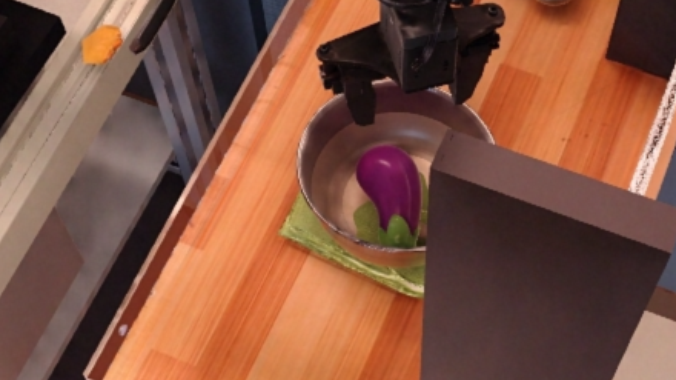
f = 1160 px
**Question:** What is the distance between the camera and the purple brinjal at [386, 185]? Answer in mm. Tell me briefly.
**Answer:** 700 millimetres from the camera.

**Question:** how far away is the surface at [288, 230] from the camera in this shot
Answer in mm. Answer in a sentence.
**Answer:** The depth is 715 millimetres.

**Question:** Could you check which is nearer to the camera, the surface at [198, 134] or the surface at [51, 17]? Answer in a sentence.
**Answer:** I'd say the surface at [51, 17].

